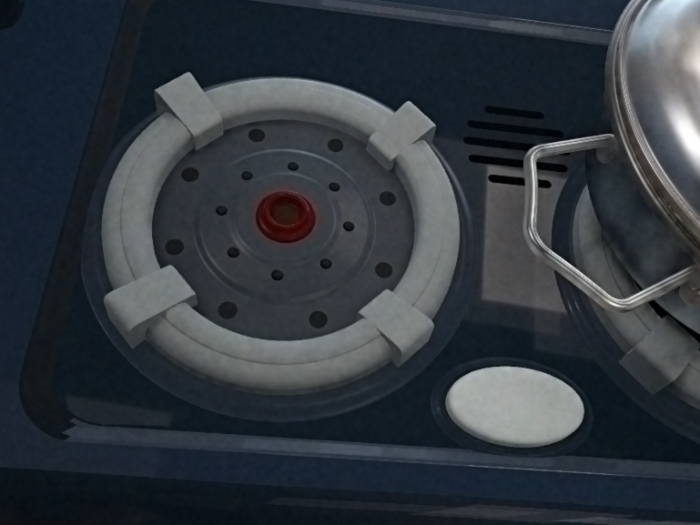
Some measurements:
Question: How far from point (168, 306) is the white oval disc located at (532, 418)? [cm]
Answer: 7.7 centimeters

Question: How far from point (612, 473) is point (283, 10)? [cm]
Answer: 14.3 centimeters

Question: How far from point (71, 278) is point (25, 515)? [cm]
Answer: 4.7 centimeters

